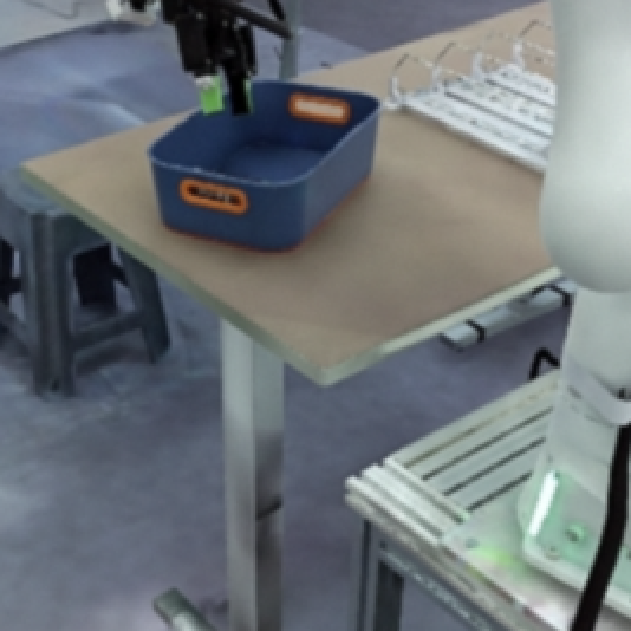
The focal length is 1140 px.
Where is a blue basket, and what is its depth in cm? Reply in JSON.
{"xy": [261, 140], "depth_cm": 146.8}
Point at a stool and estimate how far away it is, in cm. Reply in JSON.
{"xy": [53, 249], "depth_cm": 240.2}
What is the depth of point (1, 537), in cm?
220.3
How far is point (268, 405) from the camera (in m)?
1.446
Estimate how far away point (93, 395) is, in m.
2.577
